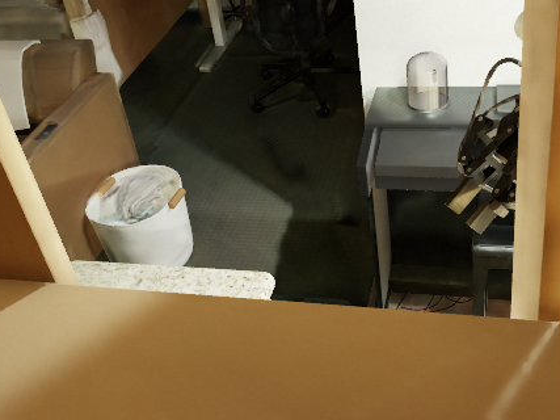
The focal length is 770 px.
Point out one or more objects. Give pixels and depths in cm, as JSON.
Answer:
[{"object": "cloche dome", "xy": [433, 78], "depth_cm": 236.7}]

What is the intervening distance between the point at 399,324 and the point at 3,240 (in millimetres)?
224

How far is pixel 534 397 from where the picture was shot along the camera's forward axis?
327 mm

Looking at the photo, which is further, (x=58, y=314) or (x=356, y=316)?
(x=58, y=314)

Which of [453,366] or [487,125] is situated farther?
[487,125]

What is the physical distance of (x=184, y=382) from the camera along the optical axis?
36.2 cm

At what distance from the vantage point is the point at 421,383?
341mm

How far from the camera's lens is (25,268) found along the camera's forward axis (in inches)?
17.31

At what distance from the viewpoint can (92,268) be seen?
1750mm

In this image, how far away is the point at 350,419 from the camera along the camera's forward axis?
331mm

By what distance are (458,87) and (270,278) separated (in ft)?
4.011

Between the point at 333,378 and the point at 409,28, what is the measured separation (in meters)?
2.254

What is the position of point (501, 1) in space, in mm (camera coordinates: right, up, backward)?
(675, 633, -2344)

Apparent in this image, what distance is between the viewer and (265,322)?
15.23 inches

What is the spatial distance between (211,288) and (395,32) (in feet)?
4.084

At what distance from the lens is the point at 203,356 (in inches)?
14.72

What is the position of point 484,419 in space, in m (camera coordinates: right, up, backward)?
(0.085, -0.087, -0.322)

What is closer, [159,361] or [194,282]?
[159,361]
